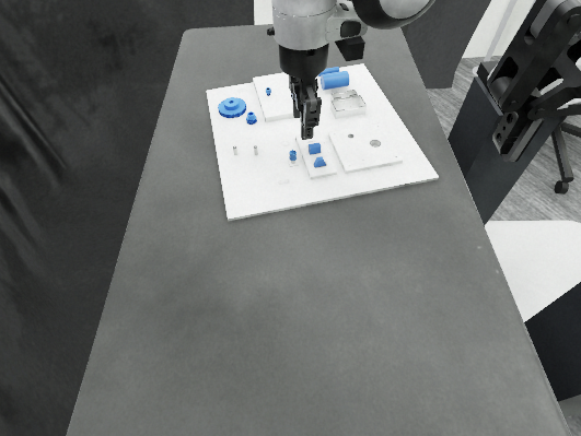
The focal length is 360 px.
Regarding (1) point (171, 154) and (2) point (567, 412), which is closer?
(1) point (171, 154)

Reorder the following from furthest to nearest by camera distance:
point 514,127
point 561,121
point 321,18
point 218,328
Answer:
1. point 561,121
2. point 218,328
3. point 321,18
4. point 514,127

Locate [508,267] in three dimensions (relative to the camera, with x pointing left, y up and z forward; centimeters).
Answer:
(-66.2, -15.0, 115.0)

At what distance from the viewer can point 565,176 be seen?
154.9 centimetres

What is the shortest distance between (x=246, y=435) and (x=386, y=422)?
0.168 metres

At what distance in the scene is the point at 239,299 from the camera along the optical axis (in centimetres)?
53.8

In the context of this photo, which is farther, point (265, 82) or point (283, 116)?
point (265, 82)

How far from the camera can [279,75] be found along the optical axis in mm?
843

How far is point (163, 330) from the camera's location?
51.1 centimetres

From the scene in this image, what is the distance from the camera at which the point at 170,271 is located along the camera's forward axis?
56.7 cm

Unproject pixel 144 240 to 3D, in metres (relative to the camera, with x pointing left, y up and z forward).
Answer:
(0.246, -0.038, 0.602)

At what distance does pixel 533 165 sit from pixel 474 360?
1550mm

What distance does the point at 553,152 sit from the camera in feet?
5.752

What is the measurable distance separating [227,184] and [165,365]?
0.322 metres

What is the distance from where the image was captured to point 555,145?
64.46 inches

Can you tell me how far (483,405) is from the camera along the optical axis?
17.92 inches

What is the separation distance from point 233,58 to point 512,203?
130.5cm
